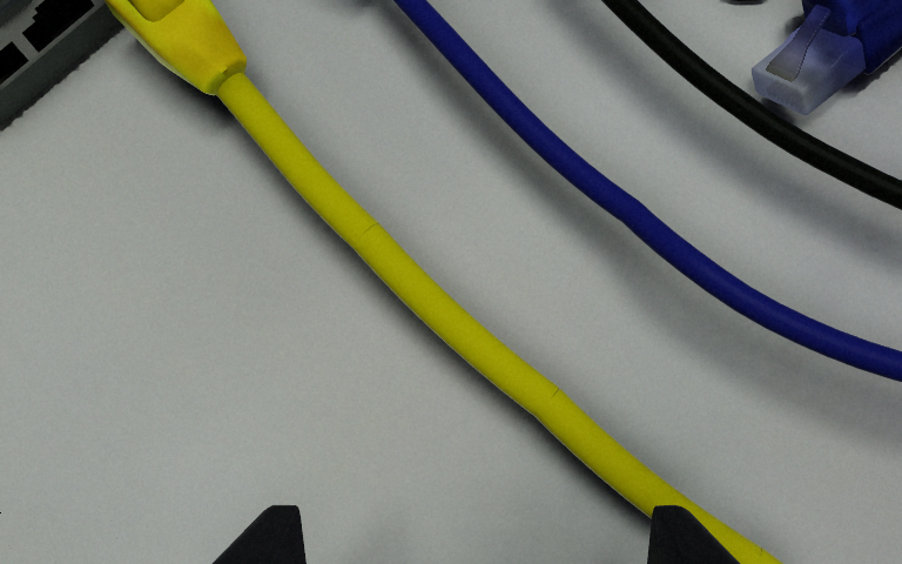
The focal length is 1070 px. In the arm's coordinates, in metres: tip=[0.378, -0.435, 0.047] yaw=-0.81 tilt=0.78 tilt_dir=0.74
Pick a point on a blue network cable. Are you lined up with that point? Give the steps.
Blue network cable: pixel (732, 289)
Where the gripper would land if lowered vertically: (471, 553)
Offset right in the image ≈ 0.037 m
Offset up in the image ≈ 0.037 m
Image right, in the arm's axes = (cos(yaw), sin(yaw)) = (cos(-0.81), sin(-0.81)) = (0.689, -0.724)
Image up, in the arm's axes = (-sin(yaw), cos(yaw)) = (0.724, 0.689)
Move = offset right × image right + offset up × image up = 0.037 × (0.689, -0.724) + 0.037 × (0.724, 0.689) = (0.052, -0.001) m
Goal = tip + move = (0.378, -0.435) + (0.052, -0.001) = (0.430, -0.436) m
Distance to move = √(0.052² + (-0.001)²) = 0.052 m
Lined up (within 0.02 m)? 0.052 ≥ 0.02, so no
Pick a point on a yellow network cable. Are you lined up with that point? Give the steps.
Yellow network cable: pixel (237, 92)
Where the gripper would land if lowered vertically: (471, 553)
Offset right in the image ≈ -0.037 m
Offset up in the image ≈ 0.071 m
Image right, in the arm's axes = (cos(yaw), sin(yaw)) = (cos(-0.81), sin(-0.81)) = (0.689, -0.724)
Image up, in the arm's axes = (-sin(yaw), cos(yaw)) = (0.724, 0.689)
Move = offset right × image right + offset up × image up = -0.037 × (0.689, -0.724) + 0.071 × (0.724, 0.689) = (0.026, 0.076) m
Goal = tip + move = (0.378, -0.435) + (0.026, 0.076) = (0.404, -0.359) m
Distance to move = √(0.026² + 0.076²) = 0.080 m
Lined up (within 0.02 m)? 0.080 ≥ 0.02, so no
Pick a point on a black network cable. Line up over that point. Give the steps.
Black network cable: pixel (836, 165)
Where the gripper would land if lowered vertically: (471, 553)
Offset right in the image ≈ 0.054 m
Offset up in the image ≈ 0.057 m
Image right, in the arm's axes = (cos(yaw), sin(yaw)) = (cos(-0.81), sin(-0.81)) = (0.689, -0.724)
Image up, in the arm's axes = (-sin(yaw), cos(yaw)) = (0.724, 0.689)
Move = offset right × image right + offset up × image up = 0.054 × (0.689, -0.724) + 0.057 × (0.724, 0.689) = (0.078, 0.000) m
Goal = tip + move = (0.378, -0.435) + (0.078, 0.000) = (0.456, -0.435) m
Distance to move = √(0.078² + 0.000²) = 0.078 m
Lined up to begin with (within 0.02 m)? 0.078 ≥ 0.02, so no
